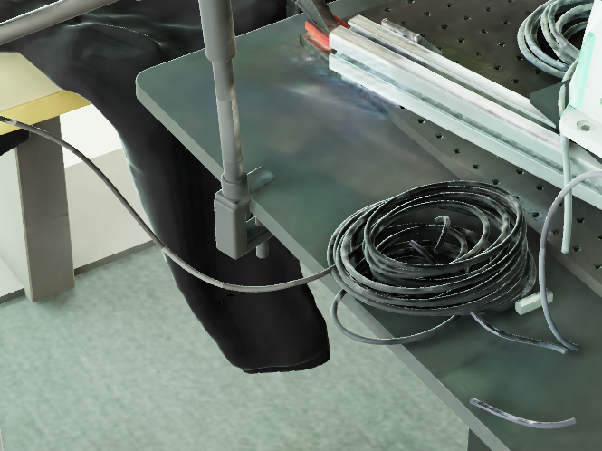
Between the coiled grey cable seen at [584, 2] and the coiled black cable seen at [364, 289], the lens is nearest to the coiled black cable.
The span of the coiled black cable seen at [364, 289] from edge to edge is 15 cm.
